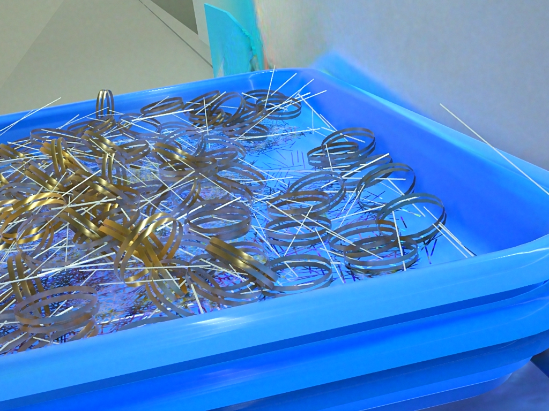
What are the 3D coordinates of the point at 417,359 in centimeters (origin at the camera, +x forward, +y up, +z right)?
(22.0, -3.8, 3.5)

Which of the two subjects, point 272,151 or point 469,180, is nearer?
point 469,180

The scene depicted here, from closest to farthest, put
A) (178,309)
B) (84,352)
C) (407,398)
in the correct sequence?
(84,352) < (407,398) < (178,309)

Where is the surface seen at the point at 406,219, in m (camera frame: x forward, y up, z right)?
(0.348, -0.005, 0.051)

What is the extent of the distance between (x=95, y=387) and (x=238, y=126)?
0.876ft

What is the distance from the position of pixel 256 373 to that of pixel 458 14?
7.50 inches

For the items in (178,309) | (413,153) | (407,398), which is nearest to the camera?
(407,398)

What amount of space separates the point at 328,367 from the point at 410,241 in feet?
0.34

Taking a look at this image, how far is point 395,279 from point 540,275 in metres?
0.04

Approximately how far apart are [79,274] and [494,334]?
0.17 metres

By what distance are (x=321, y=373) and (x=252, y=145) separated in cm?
30.6

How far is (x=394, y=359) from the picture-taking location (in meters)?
0.22

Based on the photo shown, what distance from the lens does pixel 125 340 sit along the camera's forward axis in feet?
0.67

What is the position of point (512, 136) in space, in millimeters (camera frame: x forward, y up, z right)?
(320, 25, 85)

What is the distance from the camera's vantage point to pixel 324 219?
345mm

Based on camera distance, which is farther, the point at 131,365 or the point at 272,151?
the point at 272,151

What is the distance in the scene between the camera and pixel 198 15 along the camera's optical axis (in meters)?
1.32

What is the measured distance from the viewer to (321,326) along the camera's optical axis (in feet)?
0.69

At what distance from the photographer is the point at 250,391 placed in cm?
21.4

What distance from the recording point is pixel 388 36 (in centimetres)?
44.0

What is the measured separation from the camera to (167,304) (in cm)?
26.9

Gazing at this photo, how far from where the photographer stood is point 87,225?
1.000ft

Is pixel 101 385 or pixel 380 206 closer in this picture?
pixel 101 385
